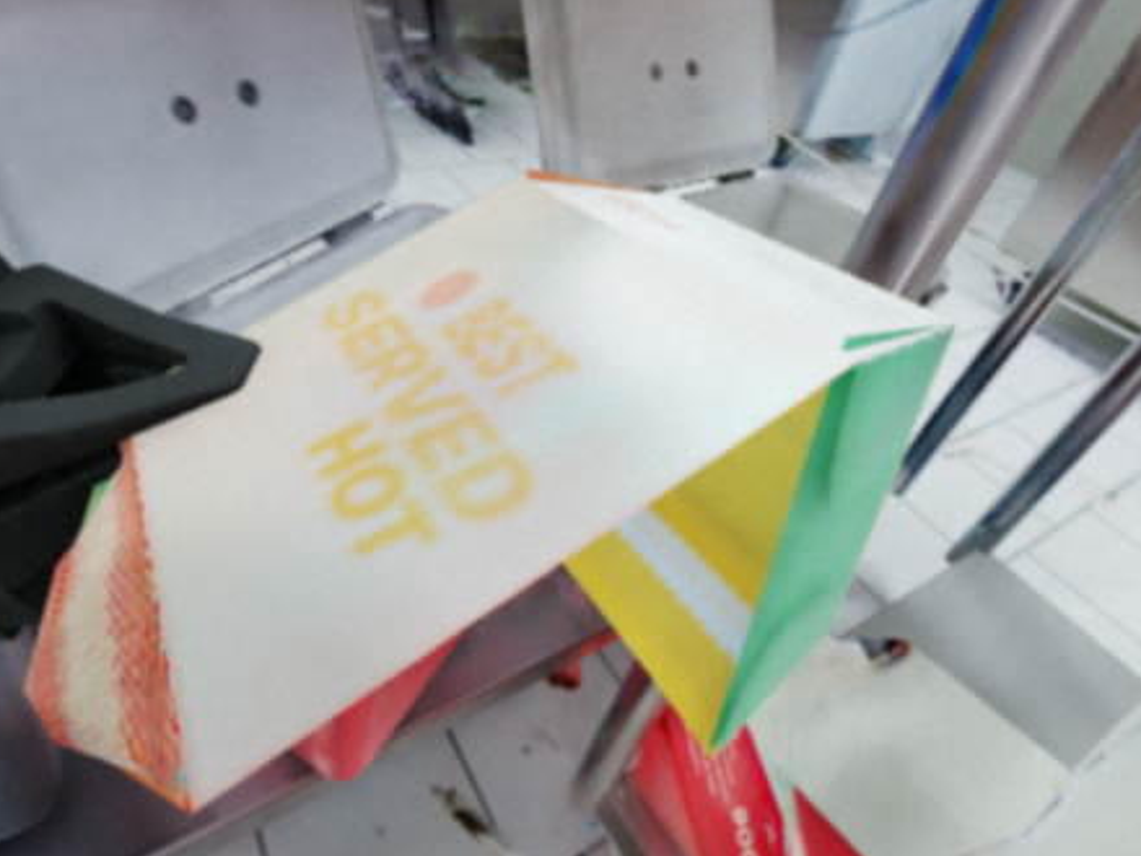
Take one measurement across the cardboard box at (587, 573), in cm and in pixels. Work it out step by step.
Real size ≈ 13.9 cm
Edge pixels: (207, 404), (796, 666)
Size in pixels = √((796 − 207)² + (666 − 404)²) = 645 px
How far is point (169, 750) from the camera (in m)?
0.096
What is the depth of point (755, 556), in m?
0.197
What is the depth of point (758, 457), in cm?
18.9
